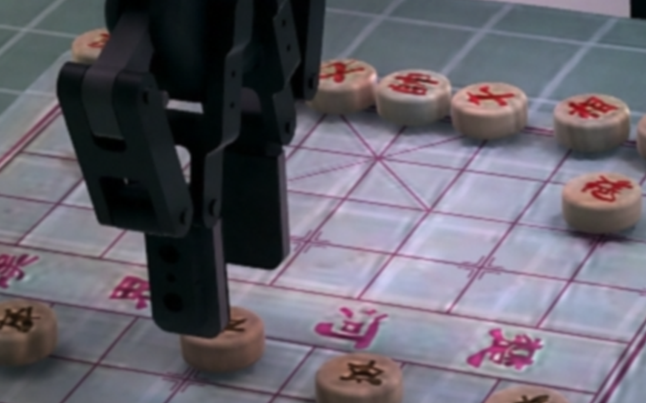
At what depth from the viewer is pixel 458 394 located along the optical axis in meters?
1.036

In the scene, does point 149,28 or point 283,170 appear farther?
point 283,170

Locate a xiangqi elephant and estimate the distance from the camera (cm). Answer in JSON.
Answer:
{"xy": [605, 129], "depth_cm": 116.3}

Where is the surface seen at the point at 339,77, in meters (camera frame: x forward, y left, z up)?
(1.204, -0.006, 0.042)

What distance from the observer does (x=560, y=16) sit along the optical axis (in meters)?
1.270

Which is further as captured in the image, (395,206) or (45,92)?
(45,92)

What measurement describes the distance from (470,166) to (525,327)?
109 mm

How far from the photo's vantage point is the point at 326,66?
121.2cm

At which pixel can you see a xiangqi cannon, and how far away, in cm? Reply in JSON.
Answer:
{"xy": [594, 198], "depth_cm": 111.6}

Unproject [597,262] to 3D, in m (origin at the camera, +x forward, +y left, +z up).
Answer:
(1.103, -0.084, -0.019)

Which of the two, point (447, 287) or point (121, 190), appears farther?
point (447, 287)

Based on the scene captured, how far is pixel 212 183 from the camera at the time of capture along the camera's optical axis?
100.5 centimetres

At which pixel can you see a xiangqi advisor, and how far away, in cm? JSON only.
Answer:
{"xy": [497, 111], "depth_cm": 117.5}

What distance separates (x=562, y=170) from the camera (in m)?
1.160

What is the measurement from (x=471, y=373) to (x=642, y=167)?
0.464 ft

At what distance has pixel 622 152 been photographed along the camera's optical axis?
3.839 ft

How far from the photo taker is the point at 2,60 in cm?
126.0

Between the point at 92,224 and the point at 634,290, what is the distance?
178 mm

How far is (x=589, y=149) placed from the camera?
1.166 m

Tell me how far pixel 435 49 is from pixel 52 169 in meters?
0.152
